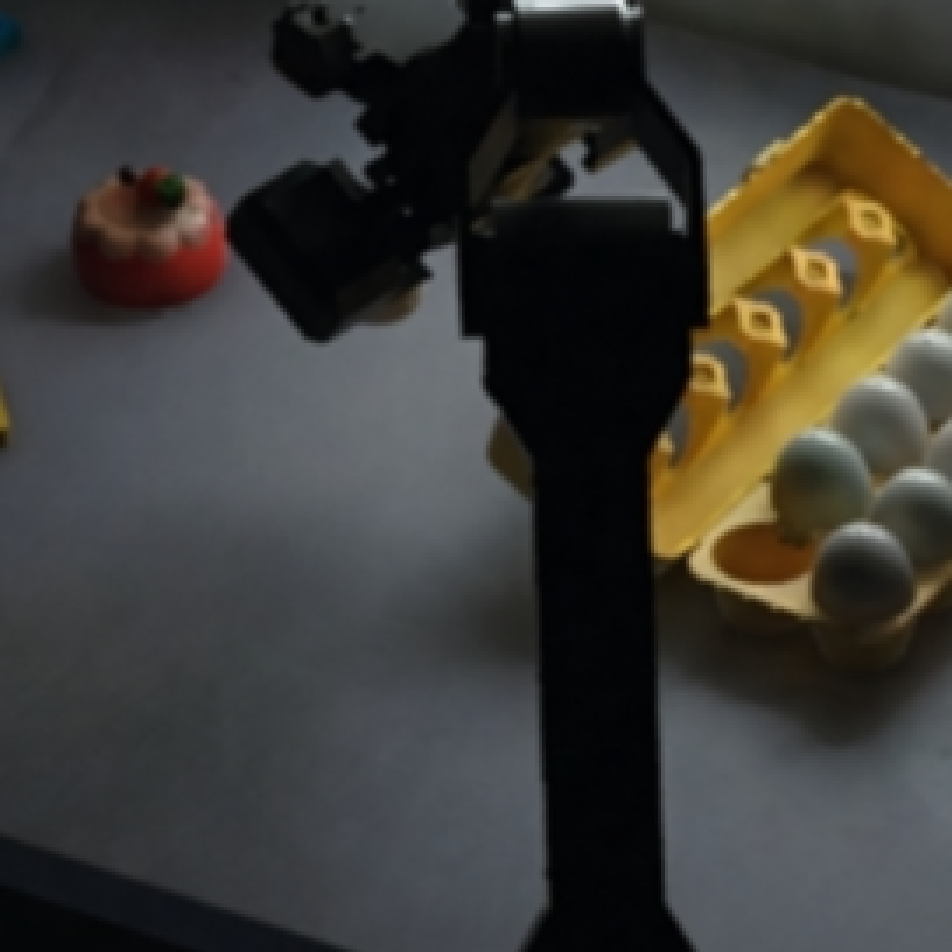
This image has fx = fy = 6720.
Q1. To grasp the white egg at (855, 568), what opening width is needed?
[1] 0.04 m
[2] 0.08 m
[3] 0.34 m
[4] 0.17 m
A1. [1]

